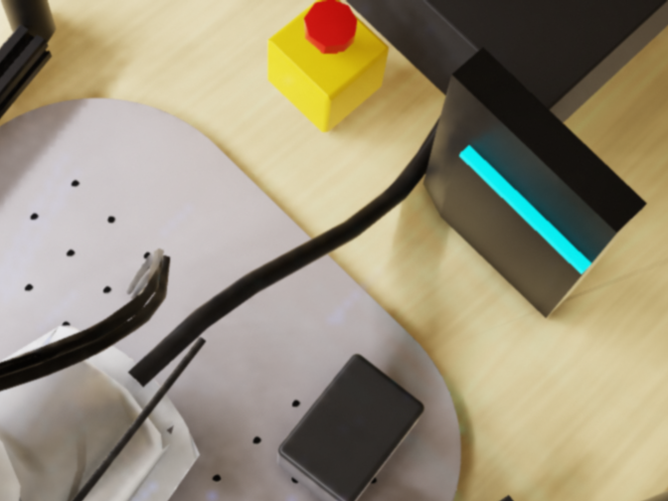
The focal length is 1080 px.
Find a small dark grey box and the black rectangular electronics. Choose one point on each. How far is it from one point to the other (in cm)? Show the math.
Small dark grey box: at (357, 447), depth: about 75.2 cm
Black rectangular electronics: at (526, 230), depth: about 77.4 cm
Offset across the image: about 19.6 cm
Depth offset = 77.4 - 75.2 = 2.2 cm
Total distance = sqrt(offset across the image^2 + depth offset^2) = sqrt(19.6^2 + 2.2^2) = 19.7 cm
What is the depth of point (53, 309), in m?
0.806
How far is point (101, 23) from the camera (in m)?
0.873
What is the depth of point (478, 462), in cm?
82.4
